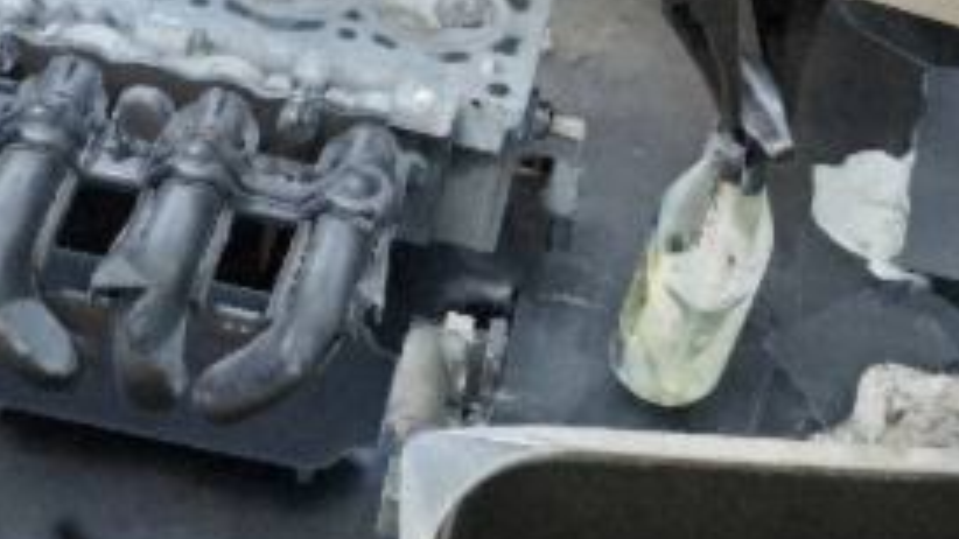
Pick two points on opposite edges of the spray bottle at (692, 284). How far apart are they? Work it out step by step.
Physical size: about 6.8 cm
Endpoints: (637, 266), (748, 304)
Size in the image = sqrt((748 - 637)^2 + (304 - 266)^2) = 117 px
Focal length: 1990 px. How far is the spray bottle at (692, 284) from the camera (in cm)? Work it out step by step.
Distance = focal length * physical size / size in the image = 1990 * 6.8 / 117 = 115.7 cm
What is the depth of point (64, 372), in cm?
102.8
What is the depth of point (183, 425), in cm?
108.7
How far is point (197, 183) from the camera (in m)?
1.044
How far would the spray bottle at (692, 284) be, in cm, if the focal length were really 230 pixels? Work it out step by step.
Distance = focal length * physical size / size in the image = 230 * 6.8 / 117 = 13.4 cm
